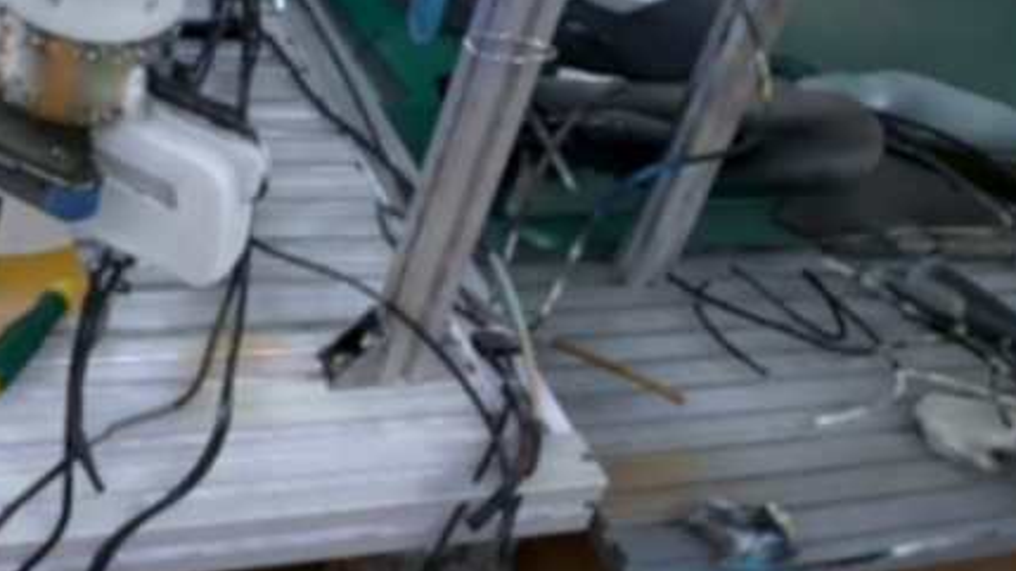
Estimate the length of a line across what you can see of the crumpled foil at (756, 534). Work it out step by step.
Physical size ~ 6.5 cm
Edges: (687, 526), (797, 539)
Apparent size = sqrt((797 - 687)**2 + (539 - 526)**2) = 111 px
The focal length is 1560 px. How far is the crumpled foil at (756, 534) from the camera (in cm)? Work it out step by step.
Distance = focal length * physical size / apparent size = 1560 * 6.5 / 111 = 91.4 cm
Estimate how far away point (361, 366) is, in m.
0.86
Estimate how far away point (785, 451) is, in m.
1.00
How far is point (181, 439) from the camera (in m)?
0.82
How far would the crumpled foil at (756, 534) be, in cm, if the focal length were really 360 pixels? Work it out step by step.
Distance = focal length * physical size / apparent size = 360 * 6.5 / 111 = 21.1 cm
